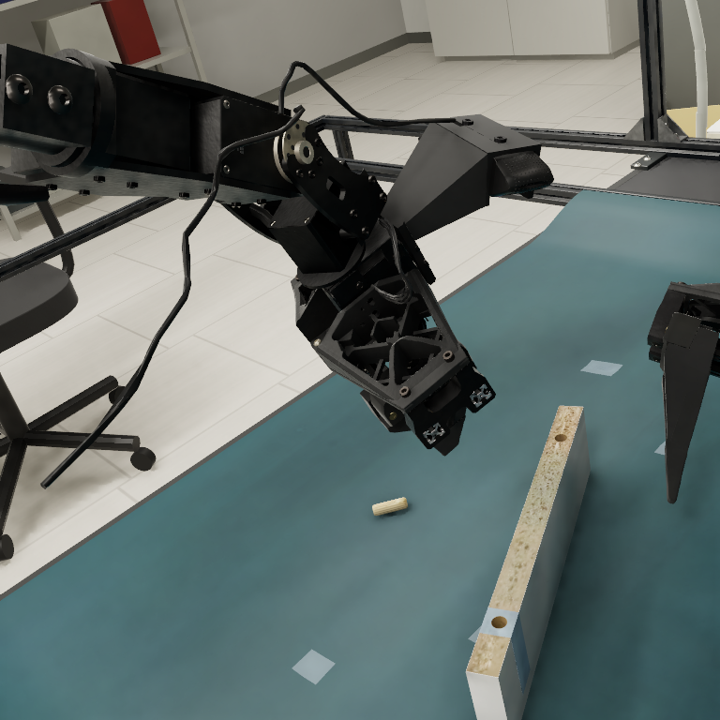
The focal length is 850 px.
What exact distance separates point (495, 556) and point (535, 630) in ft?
0.27

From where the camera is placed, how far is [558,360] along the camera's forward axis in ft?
2.37

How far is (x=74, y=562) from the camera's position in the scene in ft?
2.09

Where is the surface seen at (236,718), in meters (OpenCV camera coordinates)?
(-0.070, 0.203, 0.483)

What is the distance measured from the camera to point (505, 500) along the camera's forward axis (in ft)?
1.93

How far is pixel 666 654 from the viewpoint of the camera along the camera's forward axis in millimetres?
456

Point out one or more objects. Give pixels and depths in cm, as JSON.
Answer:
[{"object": "wooden board", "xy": [512, 626], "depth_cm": 42.6}]

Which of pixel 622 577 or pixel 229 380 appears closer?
pixel 622 577

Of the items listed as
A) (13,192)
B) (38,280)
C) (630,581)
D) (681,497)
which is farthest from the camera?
(38,280)

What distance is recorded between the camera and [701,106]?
1068 millimetres

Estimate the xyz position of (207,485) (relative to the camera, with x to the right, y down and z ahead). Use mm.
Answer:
(-122, 100, 683)

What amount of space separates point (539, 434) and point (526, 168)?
0.900 feet

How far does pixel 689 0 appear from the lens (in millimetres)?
1011

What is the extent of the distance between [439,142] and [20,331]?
1.56 metres

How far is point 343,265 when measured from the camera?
42.7 cm

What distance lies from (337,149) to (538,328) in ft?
2.83

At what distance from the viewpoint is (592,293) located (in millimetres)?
806

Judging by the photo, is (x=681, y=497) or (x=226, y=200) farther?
(x=681, y=497)
